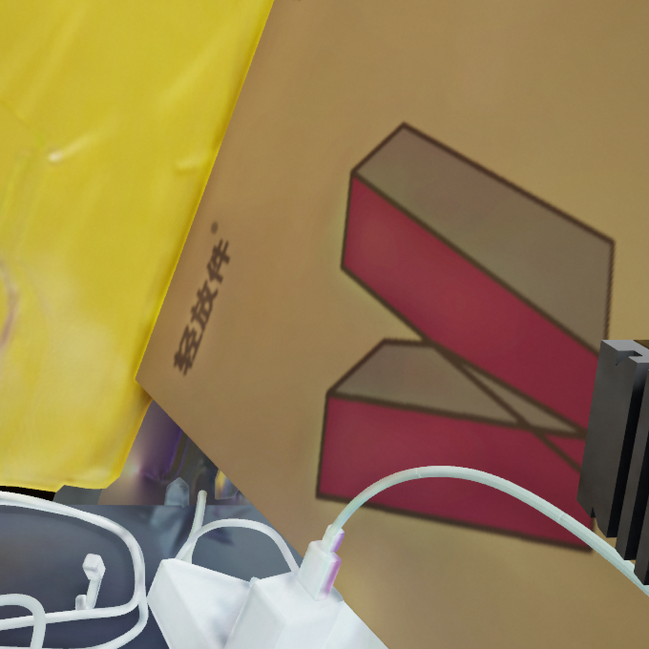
depth check: the white cable at pixel (497, 483) vs pixel (64, 410), which is farther
Pixel (64, 410).

How far is pixel (88, 19) from where the picture was taken?
About 28.5 centimetres.

From the camera, how far is the white block at pixel (213, 609)?
About 28.2 centimetres.

From where this photo was taken, how far away is pixel (359, 528)?
About 22.7 centimetres.

Which is the closer of the two, pixel (118, 424) or the white charger plug at pixel (288, 603)?
The white charger plug at pixel (288, 603).

Please estimate how far the white cable at pixel (497, 483) lies from the white block at pixel (213, 609).
About 18.6 centimetres.

Estimate depth: pixel (279, 541).
About 29.3 centimetres.

